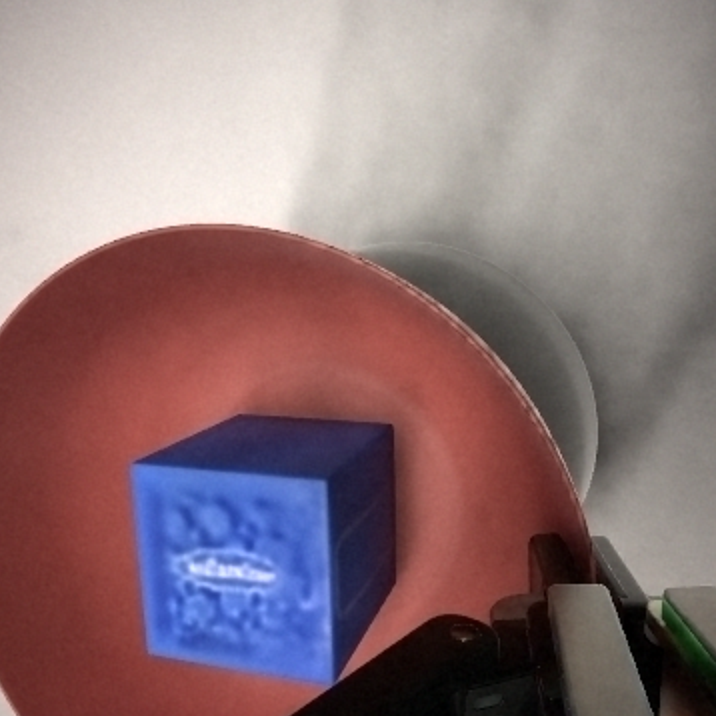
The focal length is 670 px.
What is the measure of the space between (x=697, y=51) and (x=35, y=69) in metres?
0.306

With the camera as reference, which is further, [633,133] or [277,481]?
[633,133]

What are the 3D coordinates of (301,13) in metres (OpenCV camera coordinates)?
(-0.024, -0.150, 0.299)

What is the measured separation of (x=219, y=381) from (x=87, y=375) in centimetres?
4.0

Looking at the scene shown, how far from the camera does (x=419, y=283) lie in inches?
9.80

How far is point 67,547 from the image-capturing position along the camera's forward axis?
0.704 ft

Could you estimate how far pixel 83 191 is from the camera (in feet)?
1.148

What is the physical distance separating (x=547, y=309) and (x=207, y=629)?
0.180 m

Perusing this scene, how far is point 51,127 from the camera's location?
351 millimetres

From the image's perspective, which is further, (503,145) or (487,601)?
(503,145)

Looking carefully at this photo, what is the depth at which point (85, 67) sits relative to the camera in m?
0.339

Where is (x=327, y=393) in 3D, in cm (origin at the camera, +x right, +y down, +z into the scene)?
(-1.0, 1.1, 21.2)

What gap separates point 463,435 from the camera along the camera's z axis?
19.7cm

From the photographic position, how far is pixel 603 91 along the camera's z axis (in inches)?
10.32

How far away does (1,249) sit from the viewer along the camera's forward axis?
1.223 ft

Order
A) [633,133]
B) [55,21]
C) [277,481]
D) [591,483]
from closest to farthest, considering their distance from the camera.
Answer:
[277,481] < [633,133] < [591,483] < [55,21]

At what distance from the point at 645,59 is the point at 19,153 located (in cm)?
30.4
